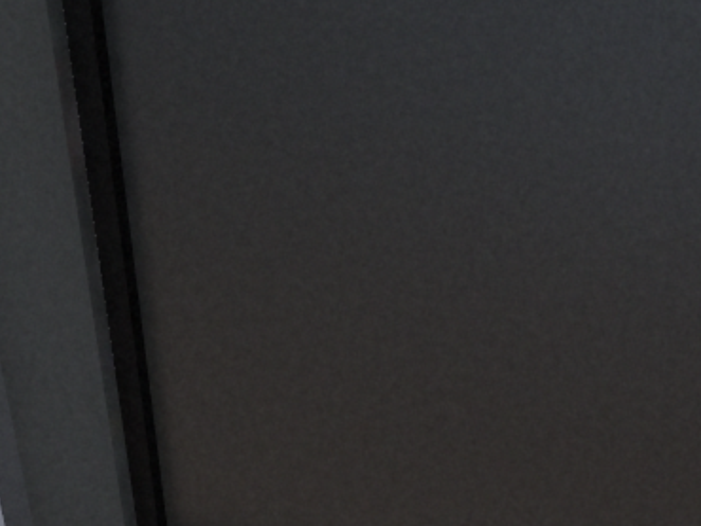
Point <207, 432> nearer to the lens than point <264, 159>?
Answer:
No
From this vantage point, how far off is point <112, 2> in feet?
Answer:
Estimated at 7.3ft.
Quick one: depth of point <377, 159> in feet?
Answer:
Roughly 7.1ft from the viewpoint.
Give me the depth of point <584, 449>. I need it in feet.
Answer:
Looks like 7.7ft.
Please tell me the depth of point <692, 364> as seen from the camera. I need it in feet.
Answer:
I'd say 7.0ft.
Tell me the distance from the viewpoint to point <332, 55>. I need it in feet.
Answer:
That's 6.9ft.
